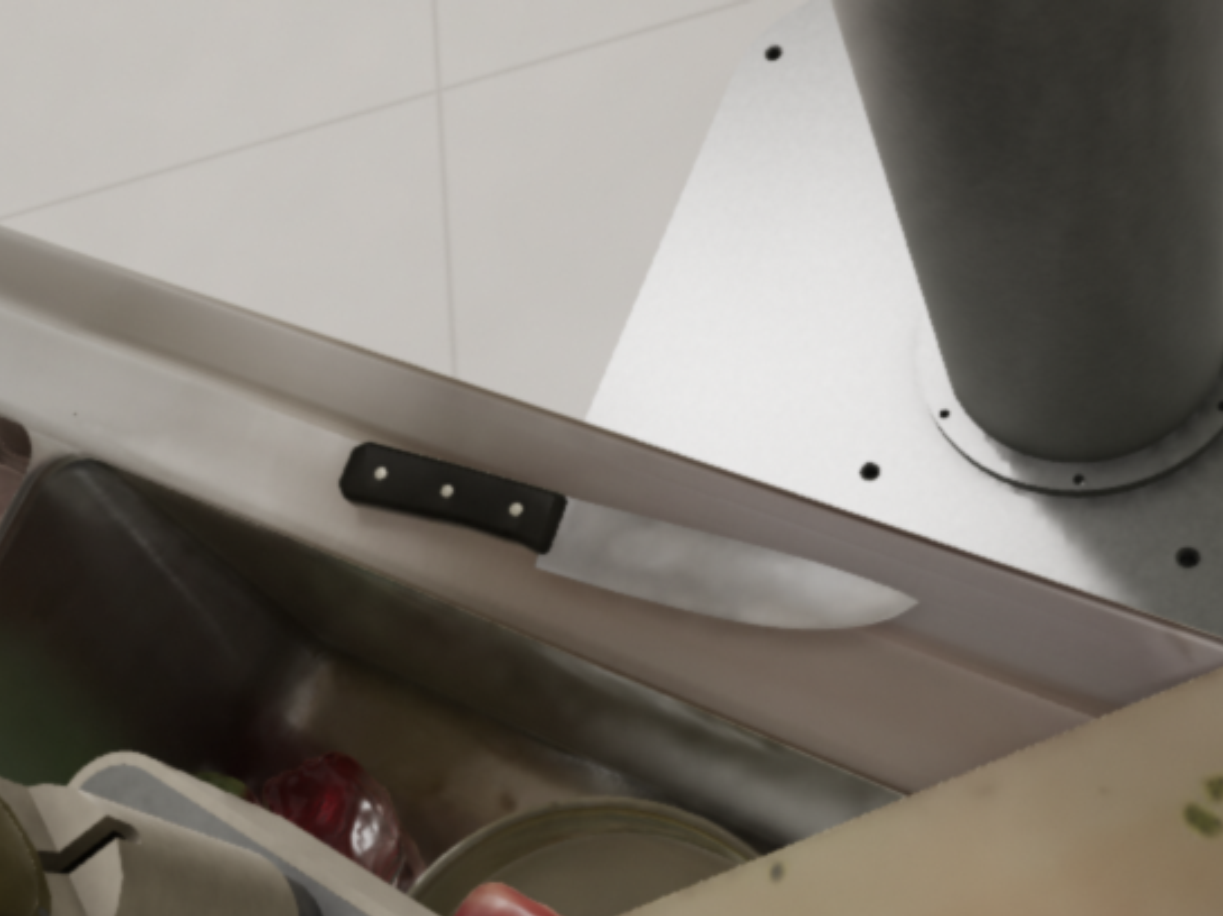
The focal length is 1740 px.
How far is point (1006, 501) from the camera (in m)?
1.04
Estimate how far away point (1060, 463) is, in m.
1.02
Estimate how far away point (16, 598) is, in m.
0.84
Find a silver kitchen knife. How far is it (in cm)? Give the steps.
Pixel: (598, 560)
Edge pixels: (341, 474), (880, 621)
Span in the image = √((880 − 341)² + (621 − 474)²) = 559 px
Physical span ≈ 22.7 cm
Distance from the camera = focal length × physical span ÷ span in the image = 1740 × 22.7 ÷ 559 = 70.7 cm
